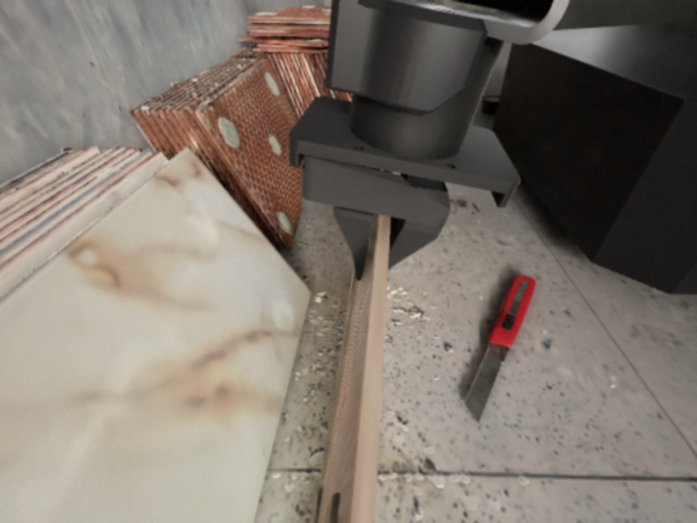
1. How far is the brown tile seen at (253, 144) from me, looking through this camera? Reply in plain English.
The camera is separated from the brown tile seen at (253, 144) by 54.0 centimetres.
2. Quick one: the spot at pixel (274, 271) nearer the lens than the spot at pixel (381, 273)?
no
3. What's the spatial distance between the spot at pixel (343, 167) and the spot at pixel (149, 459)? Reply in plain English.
A string stretched from the spot at pixel (343, 167) to the spot at pixel (149, 459) would measure 23.7 centimetres.
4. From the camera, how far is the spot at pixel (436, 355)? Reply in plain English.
The spot at pixel (436, 355) appears at a camera distance of 39.2 centimetres.
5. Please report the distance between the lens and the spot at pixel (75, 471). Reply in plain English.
Relative to the camera, the spot at pixel (75, 471) sits at a depth of 18.5 centimetres.
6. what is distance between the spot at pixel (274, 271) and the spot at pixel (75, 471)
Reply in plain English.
The distance from the spot at pixel (274, 271) to the spot at pixel (75, 471) is 26.1 centimetres.
